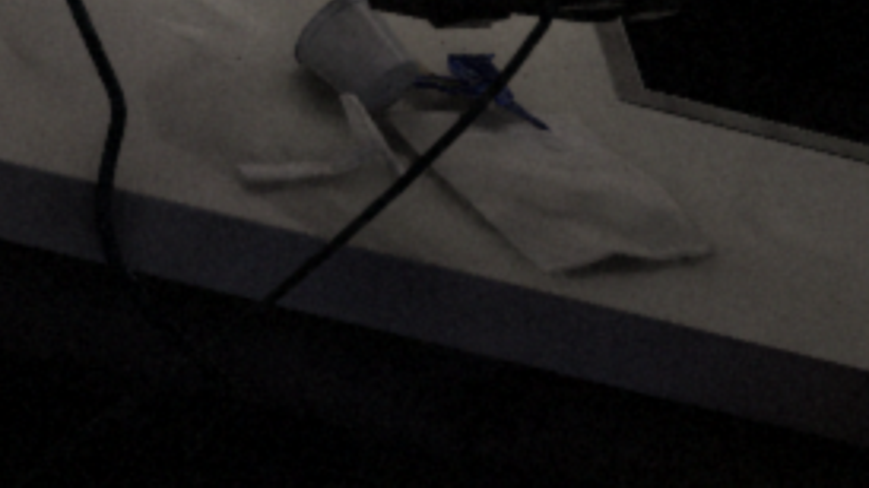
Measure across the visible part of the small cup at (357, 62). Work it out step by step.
True span ≈ 5.7 cm
Endpoints: (319, 9), (389, 105)
Span in pixels = √((389 - 319)² + (105 - 9)²) = 119 px
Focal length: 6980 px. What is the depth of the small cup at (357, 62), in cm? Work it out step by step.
Distance from the camera = focal length × true span / span in pixels = 6980 × 5.7 / 119 = 334.3 cm
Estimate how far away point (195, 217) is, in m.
3.19
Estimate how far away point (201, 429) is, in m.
3.19
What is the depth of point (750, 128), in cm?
344.1
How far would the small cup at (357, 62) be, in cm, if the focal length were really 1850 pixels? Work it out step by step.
Distance from the camera = focal length × true span / span in pixels = 1850 × 5.7 / 119 = 88.6 cm
